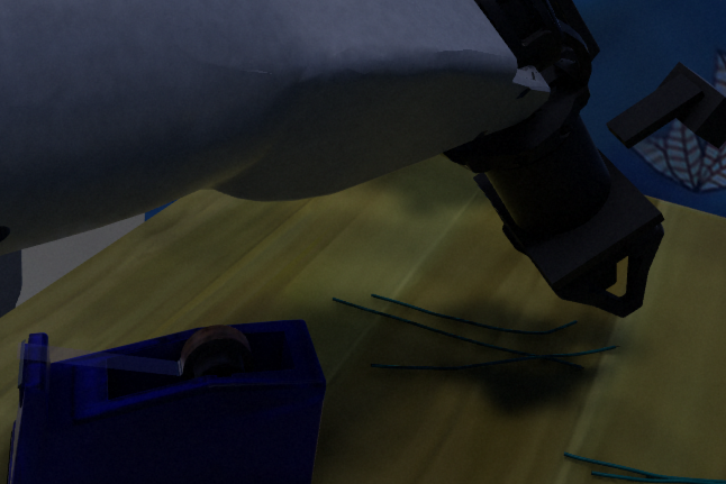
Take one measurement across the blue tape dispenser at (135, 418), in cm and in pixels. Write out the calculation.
Physical span ≈ 14.2 cm
Edges: (12, 429), (323, 403)
Span in the image = √((323 - 12)² + (429 - 403)²) = 312 px
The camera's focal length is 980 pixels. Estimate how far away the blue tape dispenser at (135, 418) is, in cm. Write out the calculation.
Depth = focal length · physical span / span in the image = 980 · 14.2 / 312 = 44.6 cm
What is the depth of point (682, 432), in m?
0.57
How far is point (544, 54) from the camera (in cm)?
44.3
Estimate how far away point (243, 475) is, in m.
0.47
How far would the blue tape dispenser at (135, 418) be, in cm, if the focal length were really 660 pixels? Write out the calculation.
Depth = focal length · physical span / span in the image = 660 · 14.2 / 312 = 30.0 cm
